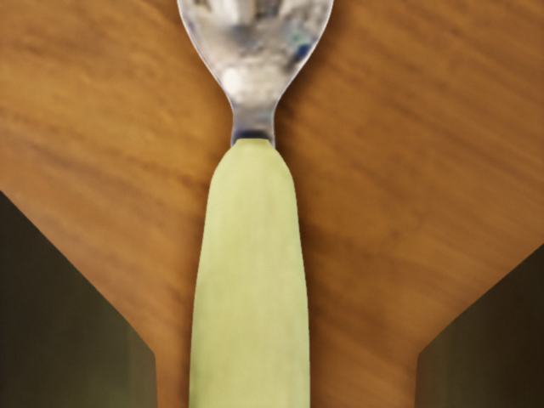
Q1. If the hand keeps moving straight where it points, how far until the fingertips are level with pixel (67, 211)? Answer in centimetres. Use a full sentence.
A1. Counting only the direction the gripper points, pixel (67, 211) is ahead of the jaw tips by 1.9 centimetres.

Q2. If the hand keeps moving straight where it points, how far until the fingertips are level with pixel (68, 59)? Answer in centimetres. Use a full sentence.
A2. Counting only the direction the gripper points, pixel (68, 59) is ahead of the jaw tips by 2.7 centimetres.

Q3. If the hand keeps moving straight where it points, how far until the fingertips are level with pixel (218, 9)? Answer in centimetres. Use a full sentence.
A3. Counting only the direction the gripper points, pixel (218, 9) is ahead of the jaw tips by 2.6 centimetres.

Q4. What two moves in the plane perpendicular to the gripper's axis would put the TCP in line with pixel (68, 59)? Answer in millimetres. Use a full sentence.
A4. In the gripper's frame, pointing the fingers straight at pixel (68, 59) calls for a shift of 44 millimetres to the left and 56 millimetres up.

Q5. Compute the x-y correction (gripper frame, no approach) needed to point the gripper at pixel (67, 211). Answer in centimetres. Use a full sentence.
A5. The in-plane displacement from the gripper axis to pixel (67, 211) amounts to 4.3 centimetres to the left and 2.6 centimetres up.

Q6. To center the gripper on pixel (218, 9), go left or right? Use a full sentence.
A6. To reach pixel (218, 9), the hand has to go left.

